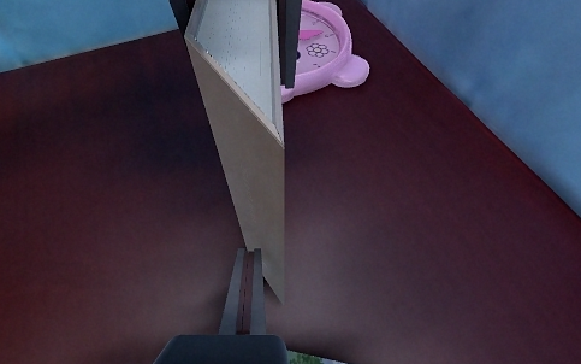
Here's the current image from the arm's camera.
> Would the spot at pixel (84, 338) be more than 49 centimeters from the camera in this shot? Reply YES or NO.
NO.
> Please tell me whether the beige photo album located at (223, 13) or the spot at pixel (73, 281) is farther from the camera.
The spot at pixel (73, 281).
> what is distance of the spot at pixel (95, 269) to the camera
About 23.0 centimeters.
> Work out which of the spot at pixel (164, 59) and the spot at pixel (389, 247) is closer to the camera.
The spot at pixel (389, 247).
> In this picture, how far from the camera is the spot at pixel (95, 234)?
About 24.6 centimeters.
